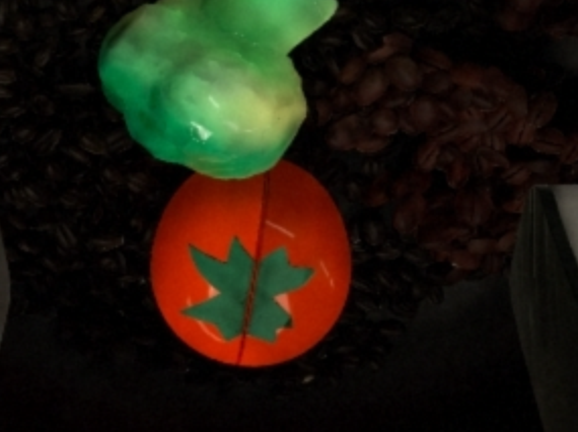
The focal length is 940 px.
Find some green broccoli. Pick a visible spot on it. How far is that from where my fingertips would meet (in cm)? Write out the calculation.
Where the fingertips would meet: pixel (259, 192), depth ≈ 13.1 cm
Green broccoli: pixel (234, 106), depth ≈ 20.9 cm
Forward = object depth − fingertip depth = 20.9 − 13.1 = 7.8 cm
Right of the fingertips ≈ -0.6 cm
Down from the fingertips ≈ -1.2 cm
Total distance = √(forward² + right² + down²) = √(7.8² + (-0.6)² + (-1.2)²) = 7.9 cm
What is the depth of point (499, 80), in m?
0.250
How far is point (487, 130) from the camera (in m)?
0.258
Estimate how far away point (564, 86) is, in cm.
27.1
